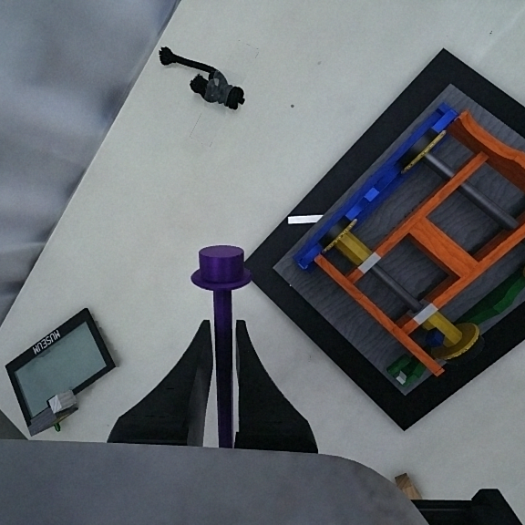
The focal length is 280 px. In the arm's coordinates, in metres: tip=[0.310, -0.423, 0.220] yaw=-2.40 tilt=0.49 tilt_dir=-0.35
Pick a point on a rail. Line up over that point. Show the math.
Rail: pixel (379, 185)
Spot straight below the gripper: (271, 287)
Error right in the image ≈ 0.105 m
Error up in the image ≈ 0.106 m
Image right, in the arm's axes = (cos(yaw), sin(yaw)) = (cos(-2.40), sin(-2.40)) = (-0.737, -0.675)
Image up, in the arm's axes = (-sin(yaw), cos(yaw)) = (0.675, -0.737)
Move = error right × image right + error up × image up = 0.105 × (-0.737, -0.675) + 0.106 × (0.675, -0.737) = (-0.006, -0.149) m
Target = tip + move = (0.310, -0.423) + (-0.006, -0.149) = (0.304, -0.572) m
Distance to move = √((-0.006)² + (-0.149)²) = 0.149 m
Lined up to begin with (within 0.02 m)? 0.149 ≥ 0.02, so no
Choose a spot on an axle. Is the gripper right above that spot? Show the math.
Axle: pixel (338, 233)
Spot straight below the gripper: (271, 287)
Error right in the image ≈ 0.066 m
Error up in the image ≈ 0.059 m
Image right, in the arm's axes = (cos(yaw), sin(yaw)) = (cos(-2.40), sin(-2.40)) = (-0.737, -0.675)
Image up, in the arm's axes = (-sin(yaw), cos(yaw)) = (0.675, -0.737)
Move = error right × image right + error up × image up = 0.066 × (-0.737, -0.675) + 0.059 × (0.675, -0.737) = (-0.009, -0.088) m
Target = tip + move = (0.310, -0.423) + (-0.009, -0.088) = (0.301, -0.511) m
Distance to move = √((-0.009)² + (-0.088)²) = 0.088 m
Lined up (within 0.02 m)? 0.088 ≥ 0.02, so no
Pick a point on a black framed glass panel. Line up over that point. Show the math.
Black framed glass panel: pixel (46, 362)
Spot straight below the gripper: (271, 287)
Error right in the image ≈ -0.313 m
Error up in the image ≈ -0.114 m
Image right, in the arm's axes = (cos(yaw), sin(yaw)) = (cos(-2.40), sin(-2.40)) = (-0.737, -0.675)
Image up, in the arm's axes = (-sin(yaw), cos(yaw)) = (0.675, -0.737)
Move = error right × image right + error up × image up = -0.313 × (-0.737, -0.675) + (-0.114) × (0.675, -0.737) = (0.154, 0.295) m
Target = tip + move = (0.310, -0.423) + (0.154, 0.295) = (0.464, -0.128) m
Distance to move = √(0.154² + 0.295²) = 0.333 m
Lined up to begin with (within 0.02 m)? 0.333 ≥ 0.02, so no
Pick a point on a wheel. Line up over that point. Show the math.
Wheel: pixel (469, 341)
Spot straight below the gripper: (271, 287)
Error right in the image ≈ 0.170 m
Error up in the image ≈ -0.030 m
Image right, in the arm's axes = (cos(yaw), sin(yaw)) = (cos(-2.40), sin(-2.40)) = (-0.737, -0.675)
Image up, in the arm's axes = (-sin(yaw), cos(yaw)) = (0.675, -0.737)
Move = error right × image right + error up × image up = 0.170 × (-0.737, -0.675) + (-0.030) × (0.675, -0.737) = (-0.146, -0.093) m
Target = tip + move = (0.310, -0.423) + (-0.146, -0.093) = (0.164, -0.516) m
Distance to move = √((-0.146)² + (-0.093)²) = 0.173 m
Lined up to begin with (within 0.02 m)? 0.173 ≥ 0.02, so no
